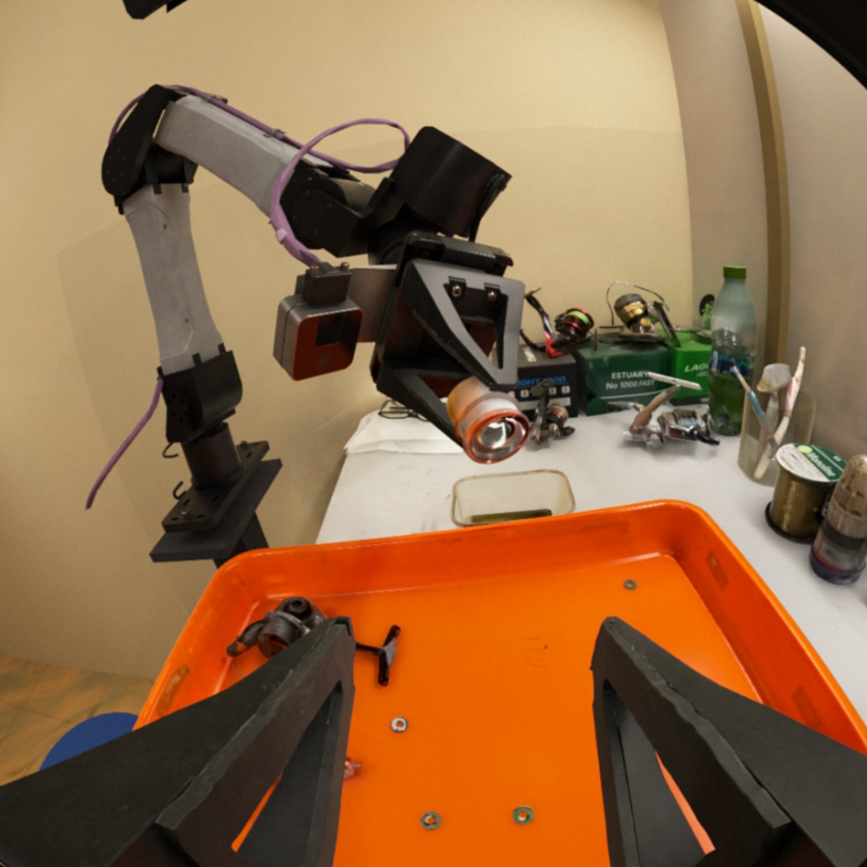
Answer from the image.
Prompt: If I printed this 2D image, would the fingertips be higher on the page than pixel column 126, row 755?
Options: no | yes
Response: yes

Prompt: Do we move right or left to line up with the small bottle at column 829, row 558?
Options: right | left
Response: right

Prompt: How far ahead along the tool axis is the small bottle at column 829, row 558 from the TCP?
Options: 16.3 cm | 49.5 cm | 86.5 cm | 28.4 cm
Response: 16.3 cm

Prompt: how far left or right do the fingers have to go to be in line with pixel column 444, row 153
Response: 2.0 cm left

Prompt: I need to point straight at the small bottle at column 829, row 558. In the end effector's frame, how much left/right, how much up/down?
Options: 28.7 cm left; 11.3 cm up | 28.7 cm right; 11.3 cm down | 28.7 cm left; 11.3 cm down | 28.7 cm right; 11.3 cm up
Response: 28.7 cm right; 11.3 cm down

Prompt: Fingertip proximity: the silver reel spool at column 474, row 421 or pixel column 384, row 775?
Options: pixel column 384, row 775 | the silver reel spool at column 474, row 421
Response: the silver reel spool at column 474, row 421

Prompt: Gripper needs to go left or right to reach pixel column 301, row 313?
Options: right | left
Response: left

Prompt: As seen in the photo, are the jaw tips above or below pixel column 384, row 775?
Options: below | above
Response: above

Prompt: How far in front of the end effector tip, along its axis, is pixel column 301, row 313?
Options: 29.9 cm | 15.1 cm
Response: 15.1 cm

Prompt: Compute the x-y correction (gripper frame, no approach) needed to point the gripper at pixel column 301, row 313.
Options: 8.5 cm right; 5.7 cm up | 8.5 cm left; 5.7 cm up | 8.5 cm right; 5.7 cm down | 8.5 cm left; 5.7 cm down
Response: 8.5 cm left; 5.7 cm up

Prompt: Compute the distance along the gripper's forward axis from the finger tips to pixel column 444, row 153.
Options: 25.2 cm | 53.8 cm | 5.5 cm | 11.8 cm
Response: 25.2 cm

